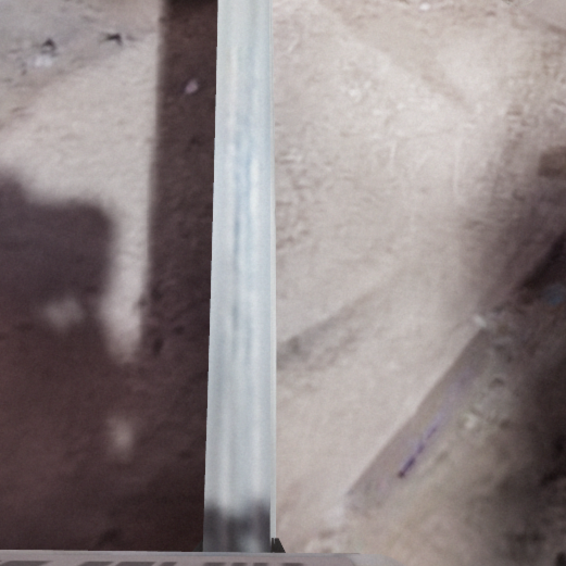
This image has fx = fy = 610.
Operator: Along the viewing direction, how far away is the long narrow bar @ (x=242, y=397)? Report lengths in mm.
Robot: 155
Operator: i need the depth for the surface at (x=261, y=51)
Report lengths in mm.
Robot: 181
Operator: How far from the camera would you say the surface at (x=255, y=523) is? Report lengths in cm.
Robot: 14.7
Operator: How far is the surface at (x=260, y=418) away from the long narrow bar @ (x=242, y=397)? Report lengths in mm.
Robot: 7
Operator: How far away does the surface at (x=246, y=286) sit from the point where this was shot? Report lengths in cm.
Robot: 16.2
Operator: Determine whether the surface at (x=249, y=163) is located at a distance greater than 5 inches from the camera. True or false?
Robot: True.
